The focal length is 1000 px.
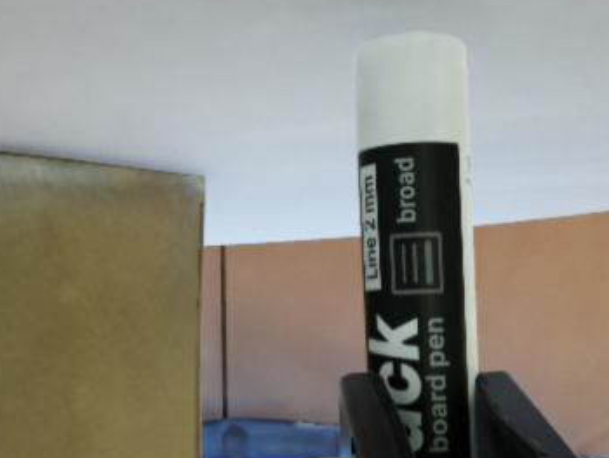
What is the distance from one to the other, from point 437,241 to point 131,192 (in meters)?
0.241

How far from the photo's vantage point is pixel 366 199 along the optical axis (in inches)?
6.43

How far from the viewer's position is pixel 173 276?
0.402m

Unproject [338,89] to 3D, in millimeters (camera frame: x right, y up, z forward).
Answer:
(8, 35, 255)

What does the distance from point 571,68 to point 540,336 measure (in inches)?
60.71

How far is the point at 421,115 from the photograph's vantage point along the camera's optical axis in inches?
6.28

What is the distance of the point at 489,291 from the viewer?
1.746 metres

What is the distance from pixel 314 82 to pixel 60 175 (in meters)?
0.138

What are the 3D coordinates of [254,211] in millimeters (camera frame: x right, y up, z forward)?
(-30, 10, 600)

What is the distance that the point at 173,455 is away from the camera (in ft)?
1.303

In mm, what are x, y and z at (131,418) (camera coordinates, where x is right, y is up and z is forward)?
(-66, -73, 378)

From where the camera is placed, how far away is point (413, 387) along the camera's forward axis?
156mm

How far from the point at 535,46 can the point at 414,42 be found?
65 millimetres

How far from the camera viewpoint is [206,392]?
180.4cm

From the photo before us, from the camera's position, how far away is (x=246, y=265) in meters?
1.809

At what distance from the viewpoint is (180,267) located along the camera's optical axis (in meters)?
0.406

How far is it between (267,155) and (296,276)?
4.695ft

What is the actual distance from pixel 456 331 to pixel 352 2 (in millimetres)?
62
